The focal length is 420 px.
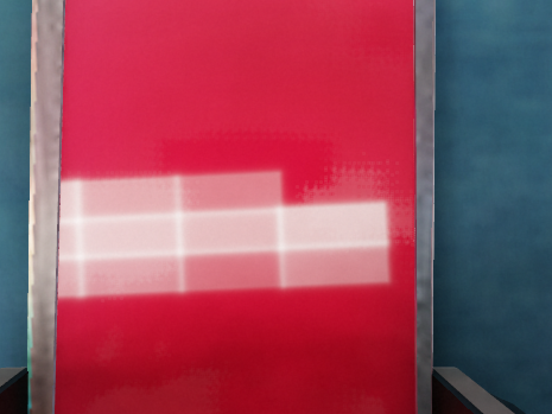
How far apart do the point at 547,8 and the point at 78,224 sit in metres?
0.128

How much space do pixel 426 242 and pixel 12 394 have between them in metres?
0.084

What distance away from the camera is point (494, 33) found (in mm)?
113

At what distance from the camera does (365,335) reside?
3.37 inches

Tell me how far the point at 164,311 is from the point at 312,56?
0.059m

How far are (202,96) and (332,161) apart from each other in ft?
0.097

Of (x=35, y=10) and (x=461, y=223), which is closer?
(x=35, y=10)

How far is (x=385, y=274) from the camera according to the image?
0.281ft

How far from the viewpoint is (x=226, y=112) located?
3.29 inches

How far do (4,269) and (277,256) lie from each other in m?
0.074

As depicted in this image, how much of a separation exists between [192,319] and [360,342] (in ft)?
0.111

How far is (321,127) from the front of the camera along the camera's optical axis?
0.085m

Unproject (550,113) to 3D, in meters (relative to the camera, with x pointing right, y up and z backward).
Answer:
(0.071, 0.025, -0.115)

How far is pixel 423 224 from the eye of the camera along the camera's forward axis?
85 millimetres

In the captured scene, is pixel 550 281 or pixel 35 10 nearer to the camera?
pixel 35 10

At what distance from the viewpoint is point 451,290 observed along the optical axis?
0.113 m

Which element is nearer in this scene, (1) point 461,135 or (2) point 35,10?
(2) point 35,10

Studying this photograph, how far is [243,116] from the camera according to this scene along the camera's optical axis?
0.084 m

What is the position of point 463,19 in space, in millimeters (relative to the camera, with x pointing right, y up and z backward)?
(49, 49, -113)

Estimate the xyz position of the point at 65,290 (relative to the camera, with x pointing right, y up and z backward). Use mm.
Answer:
(-42, -17, -82)

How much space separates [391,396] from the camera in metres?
0.086
